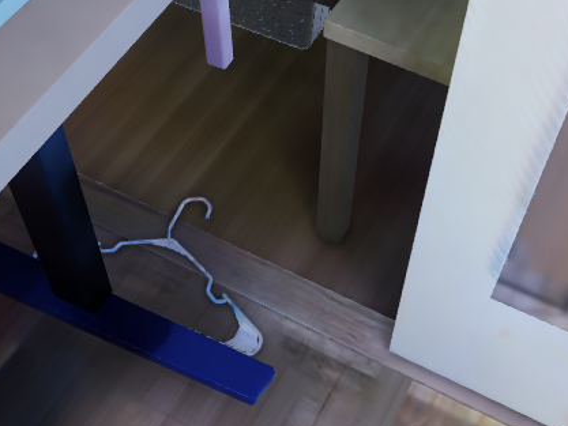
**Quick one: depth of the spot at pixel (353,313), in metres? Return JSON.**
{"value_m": 1.33}

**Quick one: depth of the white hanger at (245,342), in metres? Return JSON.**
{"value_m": 1.30}

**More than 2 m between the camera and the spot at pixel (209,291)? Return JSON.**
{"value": false}

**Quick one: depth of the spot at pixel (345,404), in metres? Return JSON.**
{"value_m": 1.25}

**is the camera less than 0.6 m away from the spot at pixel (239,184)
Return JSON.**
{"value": false}

